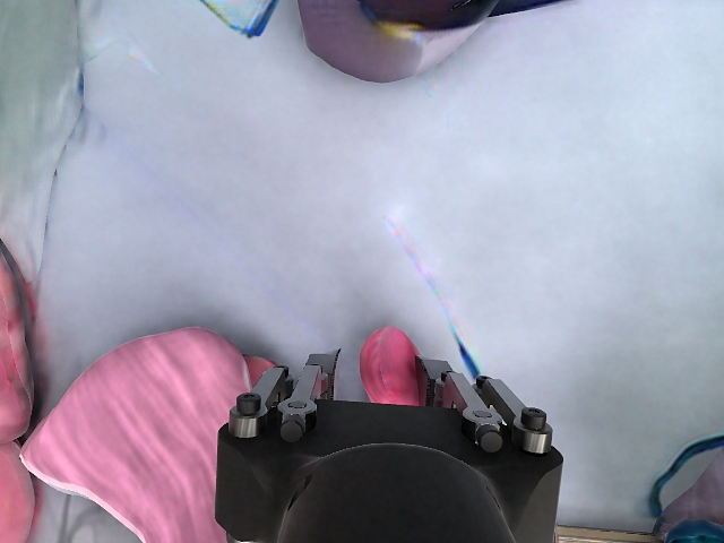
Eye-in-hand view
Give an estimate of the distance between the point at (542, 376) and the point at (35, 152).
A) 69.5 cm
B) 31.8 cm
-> B
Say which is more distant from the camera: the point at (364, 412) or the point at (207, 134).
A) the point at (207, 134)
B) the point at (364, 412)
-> A
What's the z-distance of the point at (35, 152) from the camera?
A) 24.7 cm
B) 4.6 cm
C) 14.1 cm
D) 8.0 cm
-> A
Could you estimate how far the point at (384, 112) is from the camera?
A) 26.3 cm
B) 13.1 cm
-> A
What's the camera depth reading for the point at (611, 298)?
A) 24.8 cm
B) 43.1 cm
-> A
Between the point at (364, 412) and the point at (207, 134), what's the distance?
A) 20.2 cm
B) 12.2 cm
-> A
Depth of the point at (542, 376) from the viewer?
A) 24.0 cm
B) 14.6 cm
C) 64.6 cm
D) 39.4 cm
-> A
